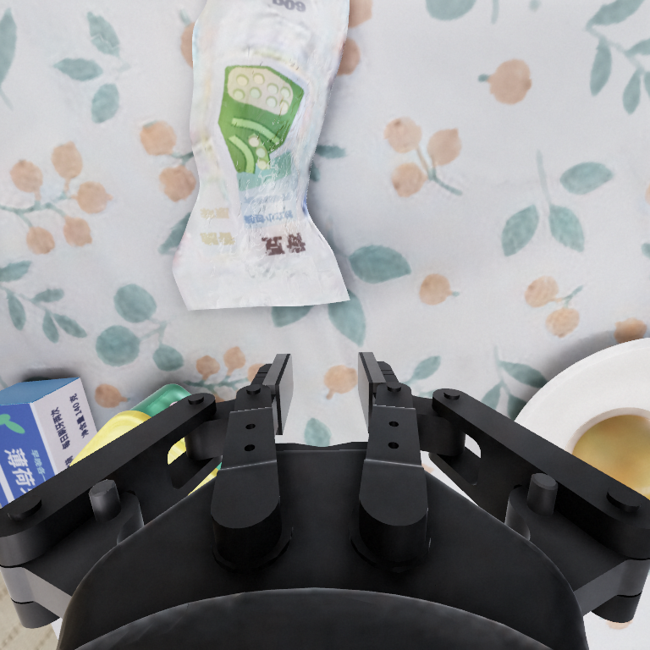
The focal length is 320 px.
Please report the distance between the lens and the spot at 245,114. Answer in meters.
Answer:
0.18 meters.
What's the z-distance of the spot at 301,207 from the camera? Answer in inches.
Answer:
8 inches.
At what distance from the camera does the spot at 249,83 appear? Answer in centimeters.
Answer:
18 centimeters.
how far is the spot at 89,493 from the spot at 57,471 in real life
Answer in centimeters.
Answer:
22 centimeters.
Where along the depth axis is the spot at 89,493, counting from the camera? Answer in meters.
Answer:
0.07 meters.
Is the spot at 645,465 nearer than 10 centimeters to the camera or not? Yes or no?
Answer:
No.
